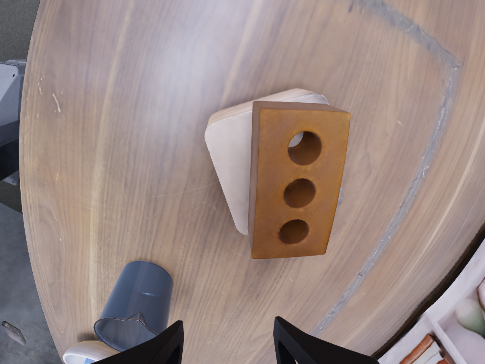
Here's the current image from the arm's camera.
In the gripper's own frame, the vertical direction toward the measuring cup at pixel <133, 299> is down.
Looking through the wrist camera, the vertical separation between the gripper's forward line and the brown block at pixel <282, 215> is 5.9 cm up.
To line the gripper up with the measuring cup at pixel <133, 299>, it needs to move 9.3 cm left.
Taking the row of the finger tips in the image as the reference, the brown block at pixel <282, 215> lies above it.
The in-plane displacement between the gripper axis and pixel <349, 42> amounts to 11.3 cm right and 20.0 cm up.
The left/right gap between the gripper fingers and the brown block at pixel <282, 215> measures 3.4 cm right.
